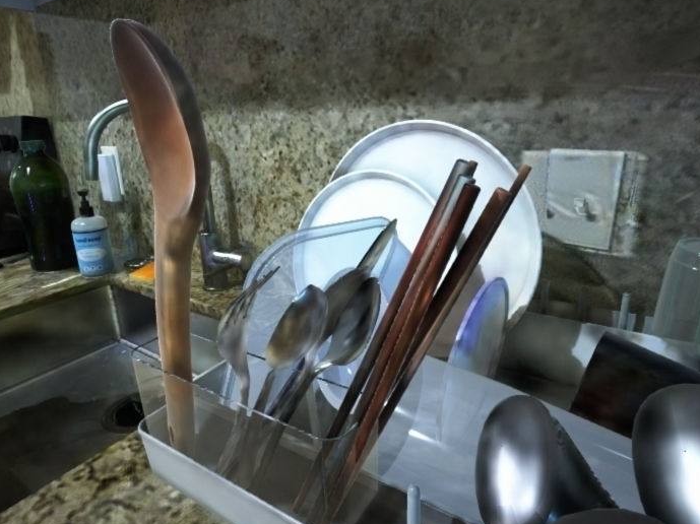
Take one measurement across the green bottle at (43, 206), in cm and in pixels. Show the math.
Physical size ≈ 26.5 cm
Edges: (34, 149), (54, 270)
Apparent size = √((54 − 34)² + (270 − 149)²) = 123 px
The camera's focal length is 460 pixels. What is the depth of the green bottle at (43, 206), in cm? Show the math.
Distance from the camera = focal length × physical size ÷ apparent size = 460 × 26.5 ÷ 123 = 99.1 cm
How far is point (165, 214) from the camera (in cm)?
24.4
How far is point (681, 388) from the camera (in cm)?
6.7
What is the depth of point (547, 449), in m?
0.076
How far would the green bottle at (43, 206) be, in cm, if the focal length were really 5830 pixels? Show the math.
Distance from the camera = focal length × physical size ÷ apparent size = 5830 × 26.5 ÷ 123 = 1256.1 cm
